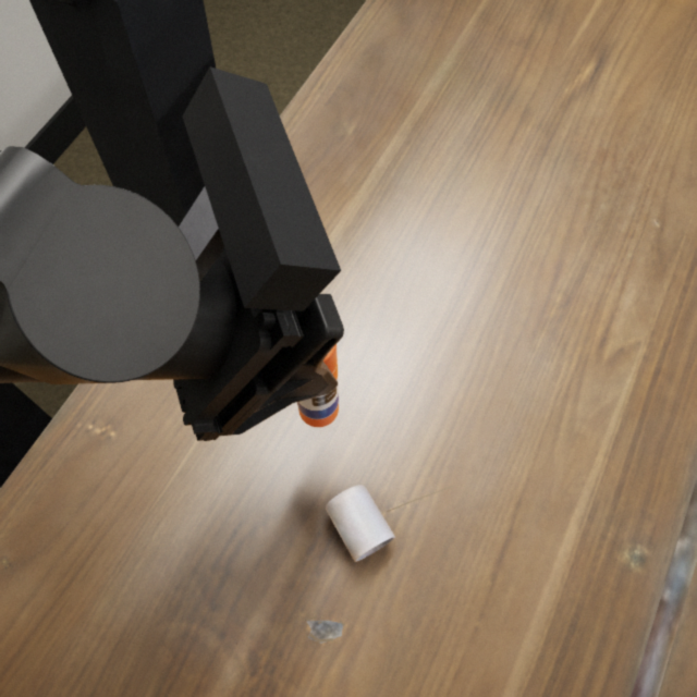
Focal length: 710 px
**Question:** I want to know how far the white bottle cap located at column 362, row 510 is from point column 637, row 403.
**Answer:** around 9.7 inches

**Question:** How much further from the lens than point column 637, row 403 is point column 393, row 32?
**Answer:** around 6.4 inches

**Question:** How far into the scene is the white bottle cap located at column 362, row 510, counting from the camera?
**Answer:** around 19.6 inches

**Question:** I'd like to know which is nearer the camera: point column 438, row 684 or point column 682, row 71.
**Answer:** point column 438, row 684

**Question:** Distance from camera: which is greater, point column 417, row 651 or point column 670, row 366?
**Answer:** point column 670, row 366

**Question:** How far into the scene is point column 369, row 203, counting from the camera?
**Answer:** around 25.4 inches

